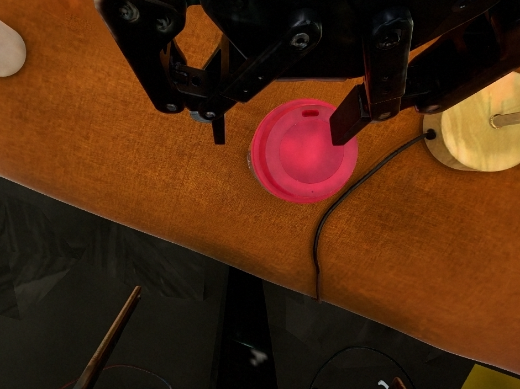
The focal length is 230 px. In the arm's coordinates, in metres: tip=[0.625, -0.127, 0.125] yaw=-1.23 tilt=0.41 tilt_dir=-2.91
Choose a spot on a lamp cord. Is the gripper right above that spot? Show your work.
Lamp cord: pixel (409, 144)
Going straight down, the gripper lands at: (271, 138)
Error right in the picture ≈ 0.183 m
Error up in the picture ≈ -0.003 m
Picture right, in the arm's axes = (cos(yaw), sin(yaw)) = (cos(-1.23), sin(-1.23)) = (0.334, -0.942)
Picture up, in the arm's axes = (-sin(yaw), cos(yaw)) = (0.942, 0.334)
Move = error right × picture right + error up × picture up = 0.183 × (0.334, -0.942) + (-0.003) × (0.942, 0.334) = (0.058, -0.173) m
New position = tip + move = (0.625, -0.127) + (0.058, -0.173) = (0.683, -0.300) m
Distance to move = √(0.058² + (-0.173)²) = 0.182 m
Lined up (within 0.02 m)? 0.182 ≥ 0.02, so no
